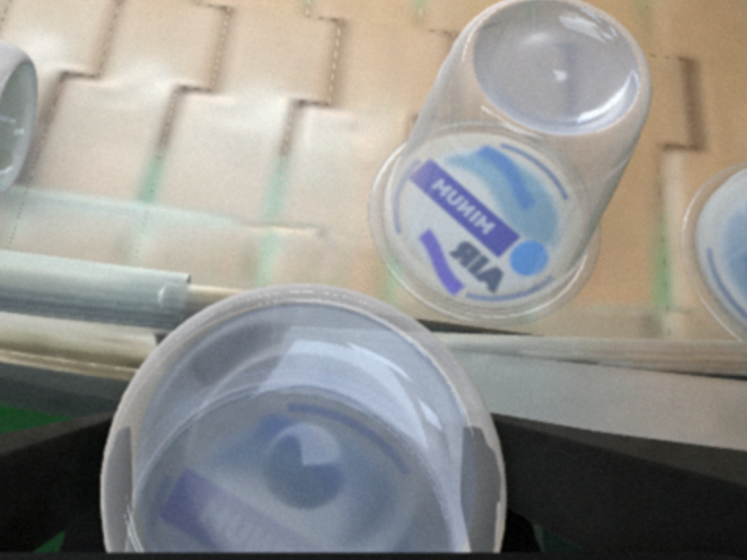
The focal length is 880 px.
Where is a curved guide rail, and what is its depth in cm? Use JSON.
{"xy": [43, 331], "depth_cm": 22.7}
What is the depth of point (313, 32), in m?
0.296
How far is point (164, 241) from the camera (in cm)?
26.0
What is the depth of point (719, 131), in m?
0.278
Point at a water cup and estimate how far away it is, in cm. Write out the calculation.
Pixel: (475, 187)
Edge pixels: (419, 111), (608, 205)
Size in pixels = √((608 - 419)² + (205 - 111)²) = 211 px
Real size ≈ 5.1 cm
Distance = focal length · real size / size in pixels = 880 · 5.1 / 211 = 21.3 cm
